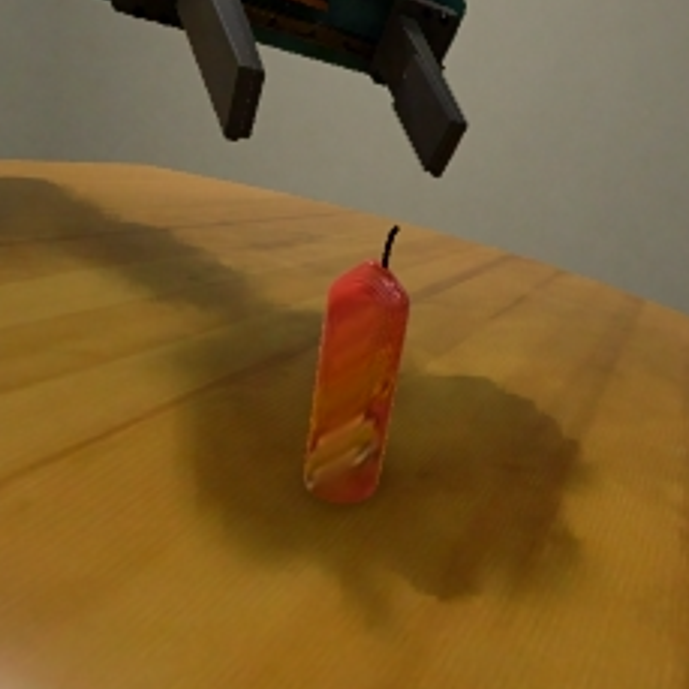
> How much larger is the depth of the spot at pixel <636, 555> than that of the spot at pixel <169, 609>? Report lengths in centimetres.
2.5
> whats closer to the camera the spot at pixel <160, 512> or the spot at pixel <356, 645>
spot at pixel <356, 645>
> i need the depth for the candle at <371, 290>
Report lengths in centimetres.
17.1
